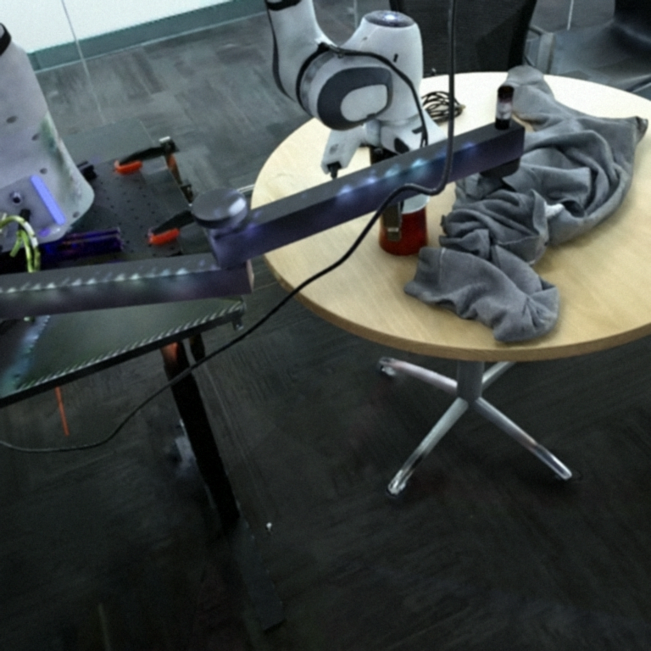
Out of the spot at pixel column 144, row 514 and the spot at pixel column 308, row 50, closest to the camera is the spot at pixel column 308, row 50.
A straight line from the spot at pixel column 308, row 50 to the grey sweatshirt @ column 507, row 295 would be 0.5 m long.
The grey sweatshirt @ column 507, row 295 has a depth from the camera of 1.1 m.
